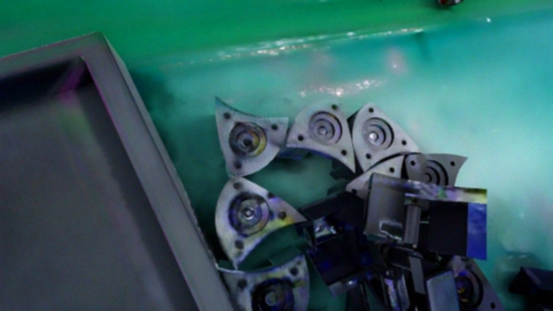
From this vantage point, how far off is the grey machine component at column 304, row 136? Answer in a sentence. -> The grey machine component at column 304, row 136 is at a depth of 8.1 inches.
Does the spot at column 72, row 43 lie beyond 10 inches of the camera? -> no
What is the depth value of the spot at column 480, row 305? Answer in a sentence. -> The distance from the camera to the spot at column 480, row 305 is 7.9 inches.
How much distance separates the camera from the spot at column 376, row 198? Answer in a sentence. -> From where the picture was taken, the spot at column 376, row 198 is about 6.4 inches away.
